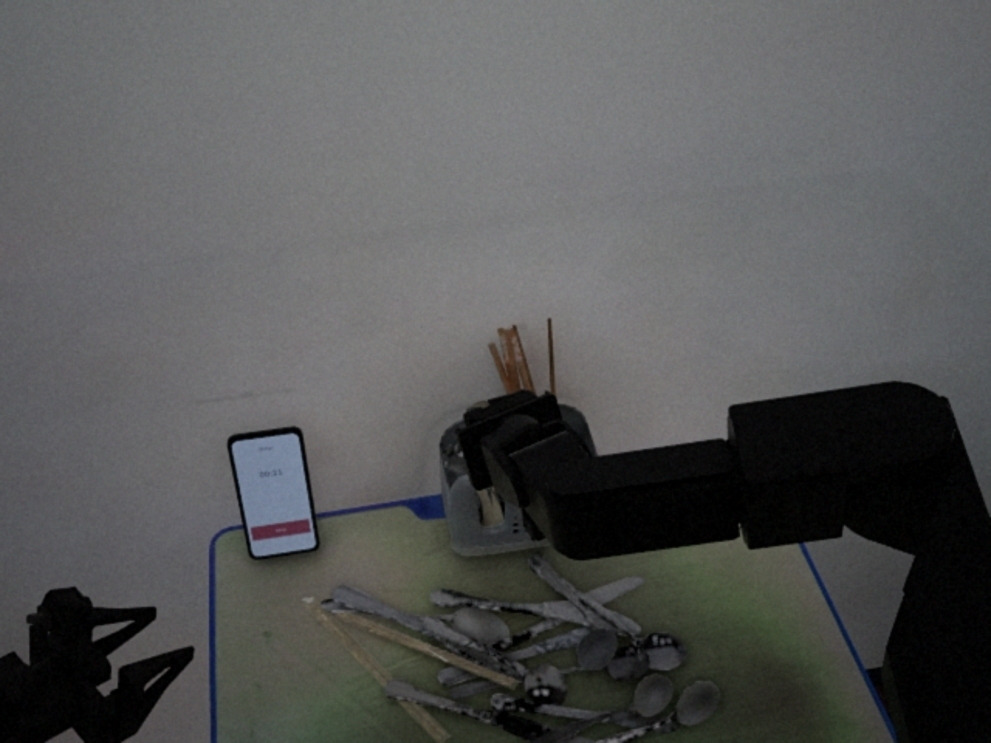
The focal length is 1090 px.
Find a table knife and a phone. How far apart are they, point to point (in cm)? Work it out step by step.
Table knife: pixel (562, 612), depth ≈ 117.1 cm
Phone: pixel (285, 486), depth ≈ 118.0 cm
Offset across the image ≈ 32.9 cm
Depth offset = 118.0 − 117.1 = 0.9 cm
Distance = √(offset across the image² + depth offset²) = √(32.9² + 0.9²) = 32.9 cm
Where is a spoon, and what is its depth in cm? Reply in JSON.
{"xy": [473, 627], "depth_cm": 115.4}
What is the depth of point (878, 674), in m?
1.912
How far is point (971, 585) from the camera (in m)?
0.762
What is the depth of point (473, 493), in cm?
114.0
